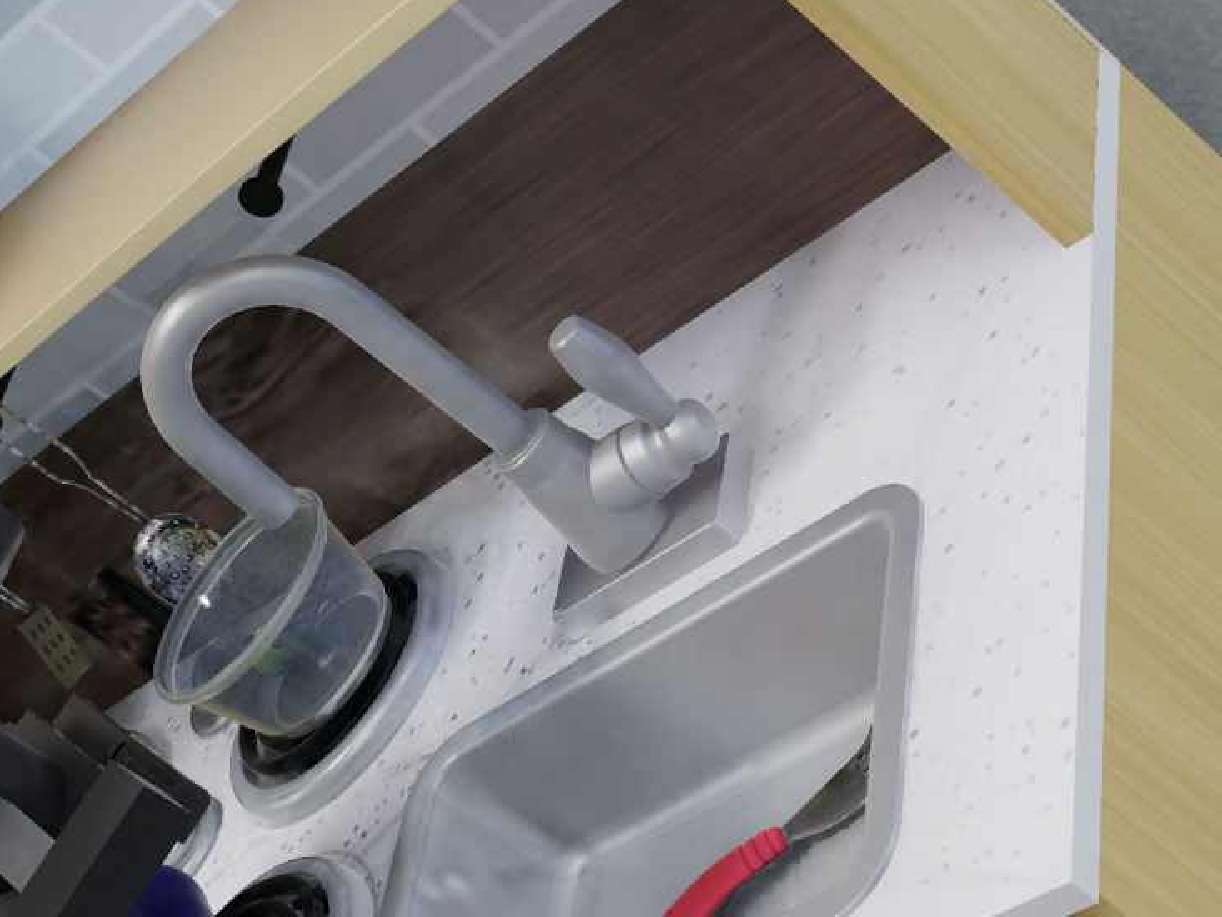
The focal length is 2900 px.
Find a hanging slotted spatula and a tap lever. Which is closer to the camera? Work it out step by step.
Hanging slotted spatula: at (79, 669), depth ~ 134.0 cm
Tap lever: at (582, 347), depth ~ 103.5 cm
Compare the depths: 103.5 < 134.0
Answer: tap lever
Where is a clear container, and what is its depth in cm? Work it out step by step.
Location: (327, 589)
Edges: (220, 716), (341, 534)
Apparent span = sqrt((341 - 220)**2 + (716 - 534)**2) = 219 px
True span ~ 9.0 cm
Depth = focal length * true span / apparent span = 2900 * 9.0 / 219 = 119.2 cm
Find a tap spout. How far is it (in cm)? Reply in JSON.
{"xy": [194, 445], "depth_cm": 107.4}
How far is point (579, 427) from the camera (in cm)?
122.9
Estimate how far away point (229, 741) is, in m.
1.319
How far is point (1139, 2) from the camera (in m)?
1.156
